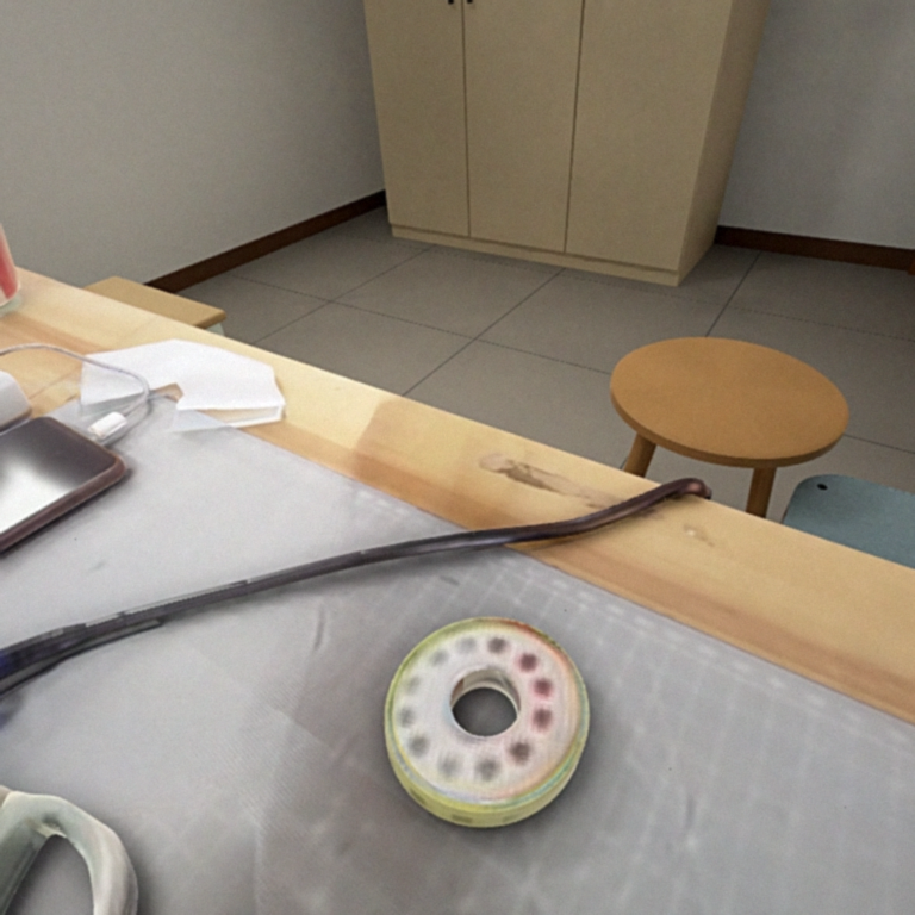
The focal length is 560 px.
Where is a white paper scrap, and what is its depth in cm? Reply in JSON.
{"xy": [219, 386], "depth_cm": 30.8}
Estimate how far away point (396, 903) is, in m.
0.132
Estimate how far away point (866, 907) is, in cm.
12.7
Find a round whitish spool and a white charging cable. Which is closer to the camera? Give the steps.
Round whitish spool: at (491, 769), depth ≈ 14.2 cm
White charging cable: at (103, 431), depth ≈ 27.1 cm
Depths: 14.2 < 27.1
Closer: round whitish spool
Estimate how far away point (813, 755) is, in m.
0.152
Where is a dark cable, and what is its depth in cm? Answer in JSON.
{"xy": [634, 505], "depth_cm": 22.4}
